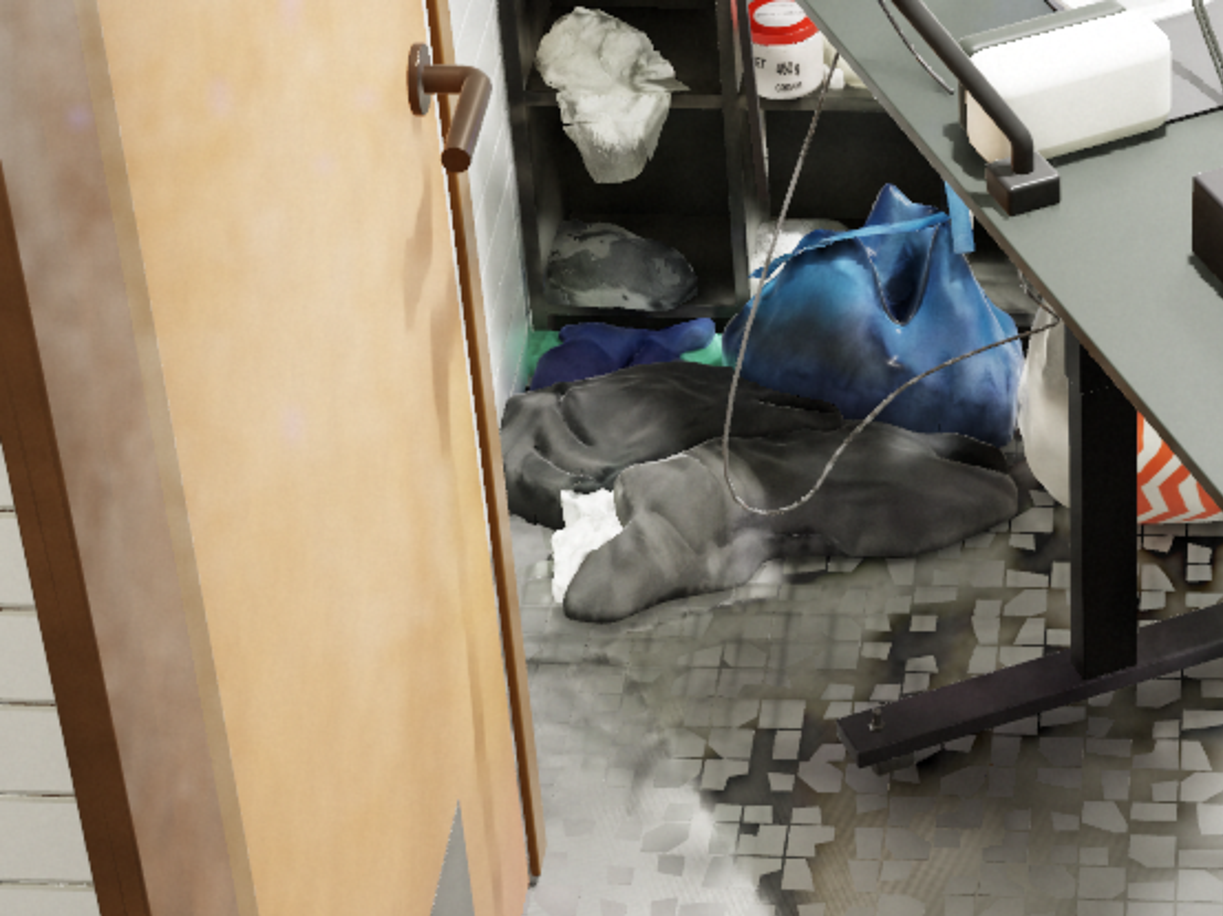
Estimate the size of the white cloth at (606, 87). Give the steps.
Physical size ≈ 19.1 cm
Edge pixels: (557, 20), (653, 151)
Apparent size = √((653 − 557)² + (151 − 20)²) = 162 px
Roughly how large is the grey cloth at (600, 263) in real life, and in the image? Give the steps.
Physical size ≈ 17.8 cm
Edge pixels: (547, 260), (692, 270)
Apparent size = √((692 − 547)² + (270 − 260)²) = 145 px
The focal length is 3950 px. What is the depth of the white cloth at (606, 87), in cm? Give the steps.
Distance = focal length × physical size ÷ apparent size = 3950 × 19.1 ÷ 162 = 465.7 cm
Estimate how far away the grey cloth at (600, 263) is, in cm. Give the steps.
Distance = focal length × physical size ÷ apparent size = 3950 × 17.8 ÷ 145 = 484.9 cm
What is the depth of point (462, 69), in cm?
341.0
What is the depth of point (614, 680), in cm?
435.5
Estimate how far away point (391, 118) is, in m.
3.33
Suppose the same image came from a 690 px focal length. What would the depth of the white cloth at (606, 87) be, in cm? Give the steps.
Distance = focal length × physical size ÷ apparent size = 690 × 19.1 ÷ 162 = 81.4 cm
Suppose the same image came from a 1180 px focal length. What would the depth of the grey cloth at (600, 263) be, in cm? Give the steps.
Distance = focal length × physical size ÷ apparent size = 1180 × 17.8 ÷ 145 = 144.9 cm
